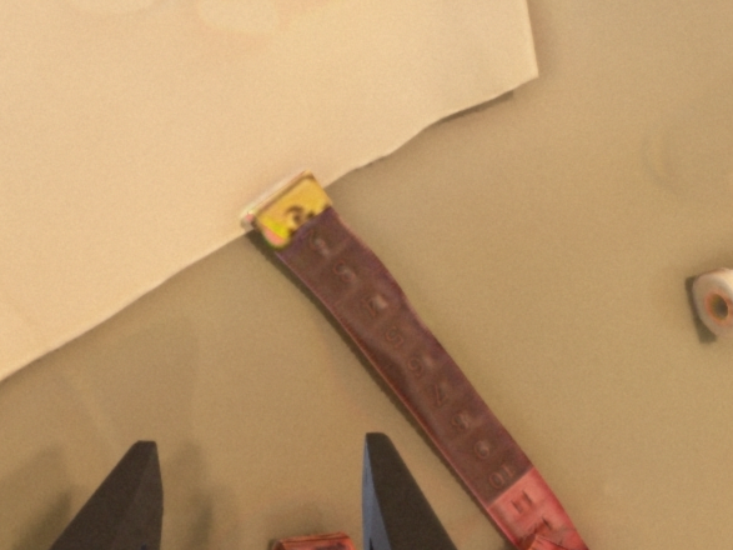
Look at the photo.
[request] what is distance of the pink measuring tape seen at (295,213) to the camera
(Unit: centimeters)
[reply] 21.8
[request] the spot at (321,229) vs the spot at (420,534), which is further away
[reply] spot at (321,229)
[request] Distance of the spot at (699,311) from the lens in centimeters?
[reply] 26.4
